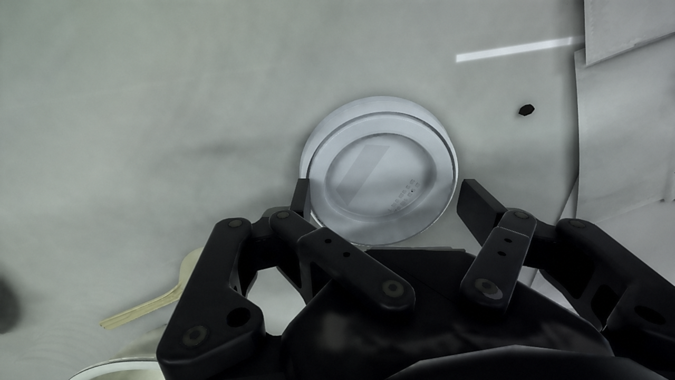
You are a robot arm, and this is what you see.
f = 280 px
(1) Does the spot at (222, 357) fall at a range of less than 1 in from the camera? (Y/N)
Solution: N
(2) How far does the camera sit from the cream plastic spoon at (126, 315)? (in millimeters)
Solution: 226 mm
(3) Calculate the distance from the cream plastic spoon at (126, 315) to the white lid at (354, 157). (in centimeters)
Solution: 22.9 cm
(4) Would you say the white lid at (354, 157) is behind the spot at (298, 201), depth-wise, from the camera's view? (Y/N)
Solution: Y
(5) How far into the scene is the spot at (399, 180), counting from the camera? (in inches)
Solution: 6.5 in
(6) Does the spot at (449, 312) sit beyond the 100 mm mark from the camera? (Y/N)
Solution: N
